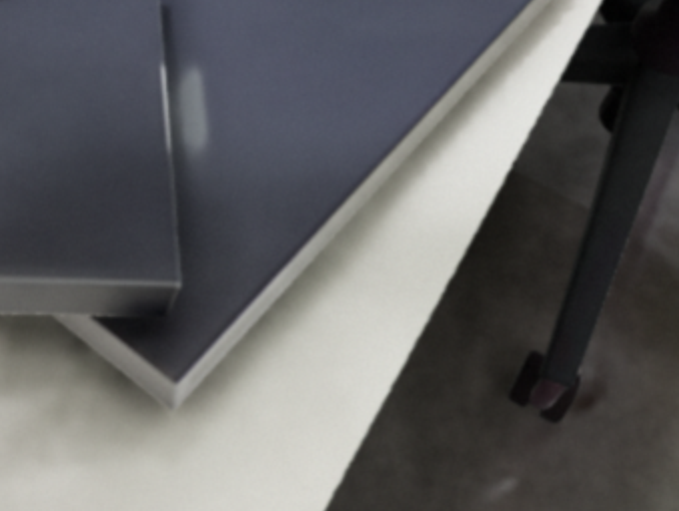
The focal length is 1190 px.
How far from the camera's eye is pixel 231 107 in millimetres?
300

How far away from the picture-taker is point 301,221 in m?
0.29

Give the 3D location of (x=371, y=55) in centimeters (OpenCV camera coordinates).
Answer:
(0.9, -5.4, 31.6)

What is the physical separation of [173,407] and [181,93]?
3.17 inches

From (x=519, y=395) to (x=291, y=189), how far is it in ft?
2.62

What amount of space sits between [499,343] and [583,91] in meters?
0.33

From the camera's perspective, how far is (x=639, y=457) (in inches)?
42.41

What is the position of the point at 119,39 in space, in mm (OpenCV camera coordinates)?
(-53, -52, 283)

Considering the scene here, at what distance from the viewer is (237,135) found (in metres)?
0.30

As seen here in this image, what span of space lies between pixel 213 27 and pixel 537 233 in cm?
89.6

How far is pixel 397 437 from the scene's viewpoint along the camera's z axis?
1.05m

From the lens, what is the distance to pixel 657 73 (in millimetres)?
1081

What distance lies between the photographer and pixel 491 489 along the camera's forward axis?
1.04 metres

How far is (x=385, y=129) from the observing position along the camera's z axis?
0.998 ft

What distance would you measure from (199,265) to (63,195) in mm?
37

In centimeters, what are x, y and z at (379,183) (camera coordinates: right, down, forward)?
(1.1, -1.9, 31.3)

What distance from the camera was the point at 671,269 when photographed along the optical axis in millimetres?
1182

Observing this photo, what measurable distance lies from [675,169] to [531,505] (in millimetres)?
413
